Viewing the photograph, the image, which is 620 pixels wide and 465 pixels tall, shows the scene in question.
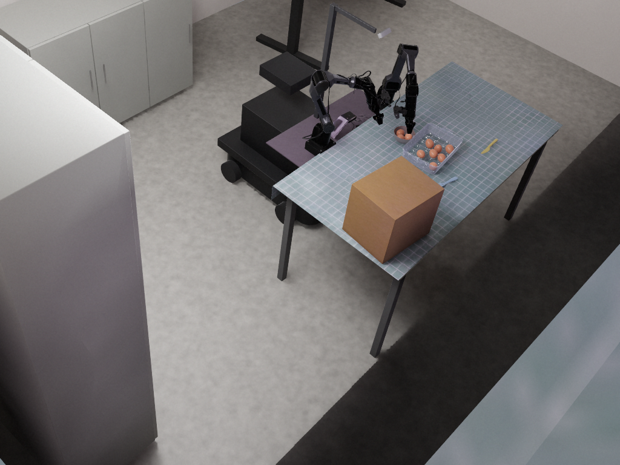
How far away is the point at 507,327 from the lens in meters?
4.09

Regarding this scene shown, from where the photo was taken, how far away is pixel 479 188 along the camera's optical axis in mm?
3733

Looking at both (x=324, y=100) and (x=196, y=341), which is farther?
(x=324, y=100)

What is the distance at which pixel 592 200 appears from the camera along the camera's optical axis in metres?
4.91

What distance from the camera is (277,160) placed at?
14.333ft

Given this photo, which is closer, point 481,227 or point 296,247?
point 296,247

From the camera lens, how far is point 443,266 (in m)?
4.35

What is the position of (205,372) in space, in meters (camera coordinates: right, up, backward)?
(-0.534, -0.716, -3.677)

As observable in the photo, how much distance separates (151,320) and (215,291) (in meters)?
0.39

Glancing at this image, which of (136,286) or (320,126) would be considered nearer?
(136,286)

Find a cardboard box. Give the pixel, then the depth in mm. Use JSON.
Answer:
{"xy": [381, 203], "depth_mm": 3147}

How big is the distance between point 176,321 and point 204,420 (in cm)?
60.7

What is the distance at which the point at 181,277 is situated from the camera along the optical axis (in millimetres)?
4072

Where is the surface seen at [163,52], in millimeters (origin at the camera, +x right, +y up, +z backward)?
(-970, 1191, -4774)

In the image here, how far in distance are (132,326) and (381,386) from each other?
1578 mm

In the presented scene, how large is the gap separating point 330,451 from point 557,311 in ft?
5.44

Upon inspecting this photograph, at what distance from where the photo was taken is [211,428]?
347.4 centimetres

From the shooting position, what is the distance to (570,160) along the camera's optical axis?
517.0cm
